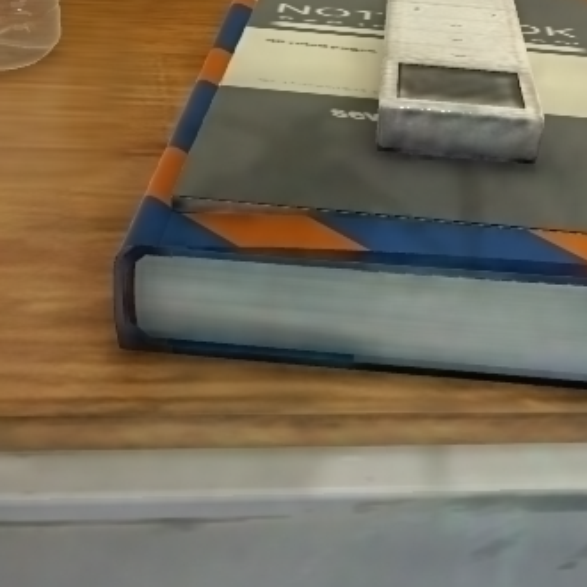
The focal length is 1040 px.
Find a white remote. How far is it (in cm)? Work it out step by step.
Position in the image: (438, 41)
Edges: (382, 60), (531, 73)
Span in the image = √((531 - 382)² + (73 - 60)²) = 150 px
True span ≈ 4.3 cm
Distance = focal length × true span / span in the image = 1040 × 4.3 / 150 = 29.8 cm
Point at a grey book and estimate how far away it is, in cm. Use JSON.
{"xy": [242, 155], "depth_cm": 27.4}
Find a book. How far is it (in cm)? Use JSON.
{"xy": [530, 287], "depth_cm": 24.5}
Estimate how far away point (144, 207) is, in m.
0.258
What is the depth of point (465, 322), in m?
0.251
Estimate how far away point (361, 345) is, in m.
0.255
